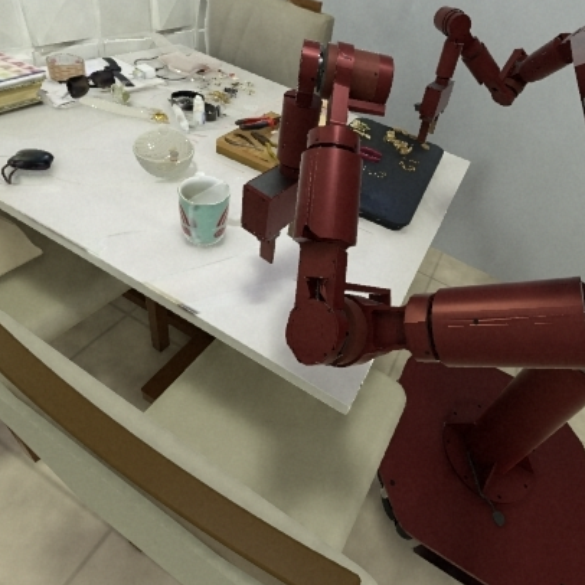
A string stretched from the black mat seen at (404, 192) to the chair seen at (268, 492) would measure 0.659 meters.
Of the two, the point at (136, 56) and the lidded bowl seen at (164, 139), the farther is the point at (136, 56).
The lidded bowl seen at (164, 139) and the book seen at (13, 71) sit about 0.437 meters from each other.
